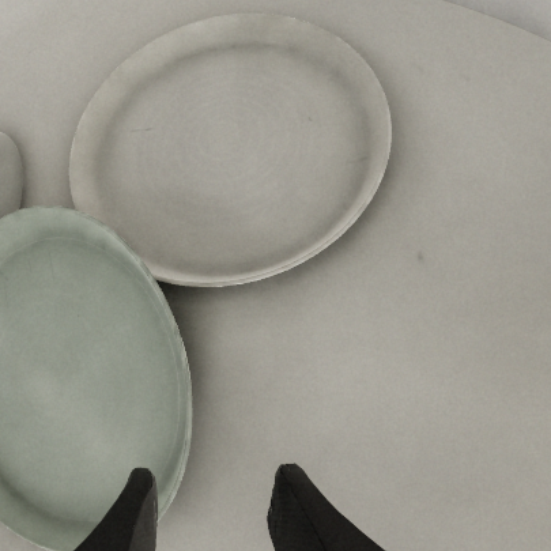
**Question:** Estimate the camera's range to the white round dish seen at (230, 199).
**Answer:** About 0.194 m

**Question:** What distance is there between the green round dish seen at (18, 377) and pixel (302, 36)?
**Answer:** About 0.269 m

**Question:** What's the straight distance from pixel (166, 543) over to the white round dish seen at (230, 199)?
**Answer:** About 0.185 m

**Question:** Find the depth of the green round dish seen at (18, 377).
**Answer:** About 0.170 m

**Question:** how far pixel (72, 495) from pixel (527, 319)
**Answer:** About 0.248 m

**Question:** Tell which is farther away: pixel (302, 36) or pixel (166, 543).
**Answer:** Pixel (302, 36)

**Question:** Estimate how far pixel (314, 388) lies from pixel (444, 154) in the physical scene.
**Answer:** About 0.142 m

**Question:** Compare pixel (444, 154) with pixel (527, 319): which one is closer to the camera?
**Answer:** Pixel (527, 319)

